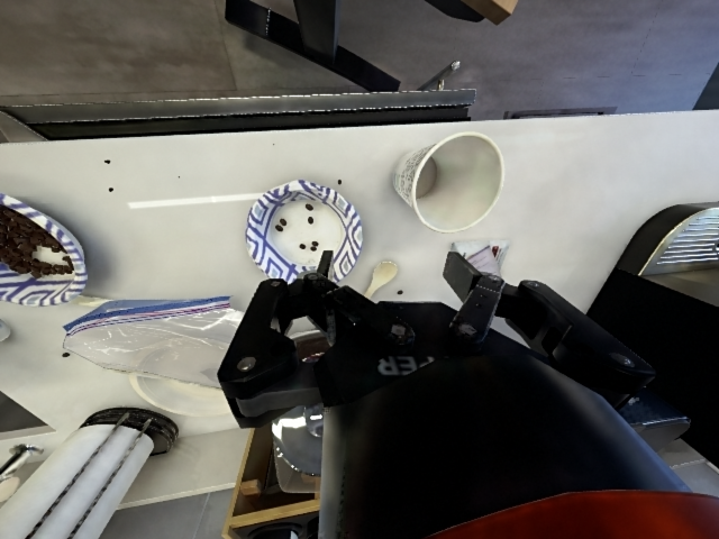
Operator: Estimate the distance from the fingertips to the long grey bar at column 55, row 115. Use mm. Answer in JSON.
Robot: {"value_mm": 437}
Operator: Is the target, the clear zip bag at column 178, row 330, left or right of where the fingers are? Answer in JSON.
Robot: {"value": "left"}
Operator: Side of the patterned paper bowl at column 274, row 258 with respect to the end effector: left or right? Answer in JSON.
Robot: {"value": "left"}
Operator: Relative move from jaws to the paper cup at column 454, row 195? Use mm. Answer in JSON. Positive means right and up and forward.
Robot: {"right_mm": 96, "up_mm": 29, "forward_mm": 107}
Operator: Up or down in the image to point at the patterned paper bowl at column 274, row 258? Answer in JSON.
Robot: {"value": "down"}
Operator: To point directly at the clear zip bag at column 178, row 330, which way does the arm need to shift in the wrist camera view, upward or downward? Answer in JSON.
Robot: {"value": "down"}
